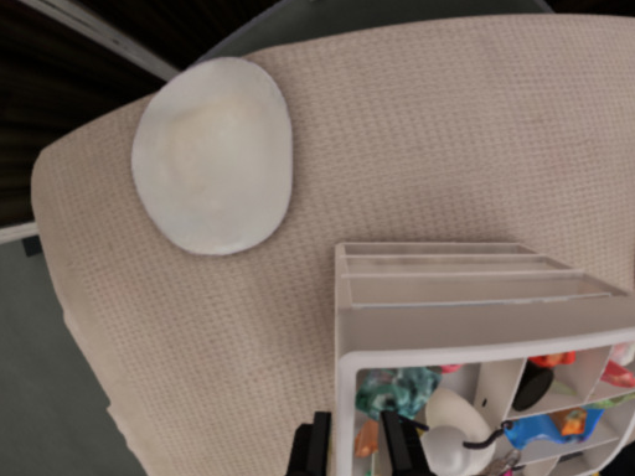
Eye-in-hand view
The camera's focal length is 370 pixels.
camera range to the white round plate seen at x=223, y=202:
0.38 m.
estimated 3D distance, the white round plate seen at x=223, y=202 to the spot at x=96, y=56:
0.53 m.
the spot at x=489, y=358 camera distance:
0.14 m.
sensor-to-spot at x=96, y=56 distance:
0.59 m.
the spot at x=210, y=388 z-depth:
0.42 m.
